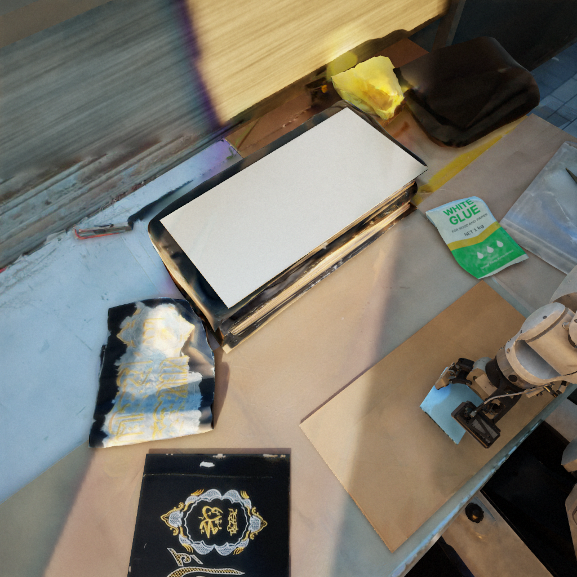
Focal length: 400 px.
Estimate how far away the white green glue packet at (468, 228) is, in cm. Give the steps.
Physical span ~ 20.9 cm
Edges: (447, 203), (501, 269)
Span in pixels = sqrt((501 - 447)**2 + (269 - 203)**2) = 85 px
Distance from the camera = focal length * physical span / span in pixels = 400 * 20.9 / 85 = 98.4 cm
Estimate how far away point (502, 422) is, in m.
0.790
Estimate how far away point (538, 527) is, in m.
1.124
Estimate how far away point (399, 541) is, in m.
0.709
